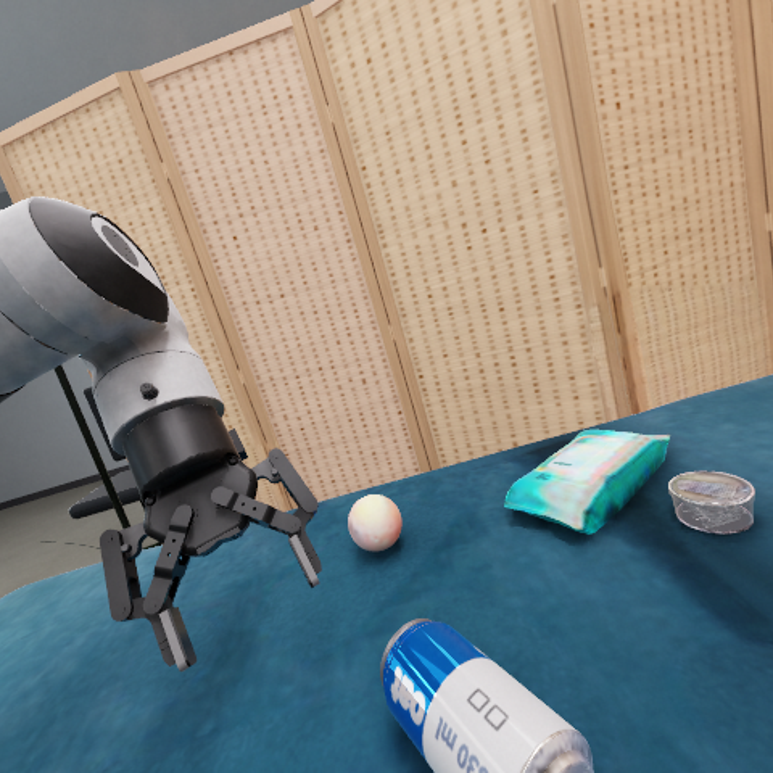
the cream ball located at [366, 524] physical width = 0.062 meters
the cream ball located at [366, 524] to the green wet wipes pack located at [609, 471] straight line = 0.268 meters
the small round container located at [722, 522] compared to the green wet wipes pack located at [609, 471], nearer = the small round container
